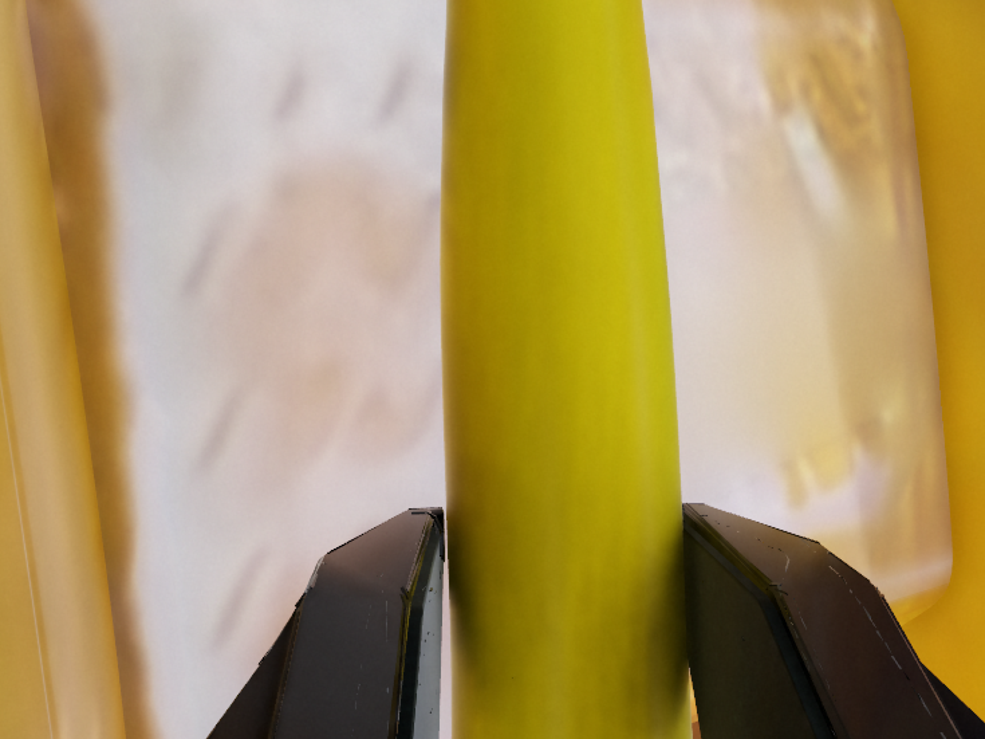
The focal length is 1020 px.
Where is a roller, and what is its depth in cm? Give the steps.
Position in the image: (584, 160)
Edge pixels: (442, 383), (675, 378)
Size in pixels = √((675 - 442)² + (383 - 378)²) = 233 px
Actual size ≈ 2.1 cm
Distance from the camera = focal length × actual size / size in pixels = 1020 × 2.1 / 233 = 9.2 cm
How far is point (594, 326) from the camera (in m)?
0.087
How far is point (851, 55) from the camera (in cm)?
16.5
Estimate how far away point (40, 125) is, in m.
0.104
